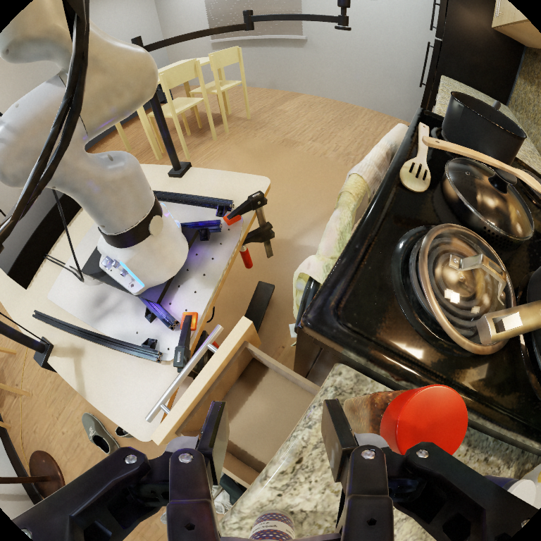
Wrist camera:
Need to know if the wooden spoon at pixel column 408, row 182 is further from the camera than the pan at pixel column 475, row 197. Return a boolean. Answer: true
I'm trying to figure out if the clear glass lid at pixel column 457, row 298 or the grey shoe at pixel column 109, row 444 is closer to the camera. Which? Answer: clear glass lid
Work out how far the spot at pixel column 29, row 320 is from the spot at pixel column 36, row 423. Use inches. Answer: 50.7
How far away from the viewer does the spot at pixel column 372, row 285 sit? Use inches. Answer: 10.4
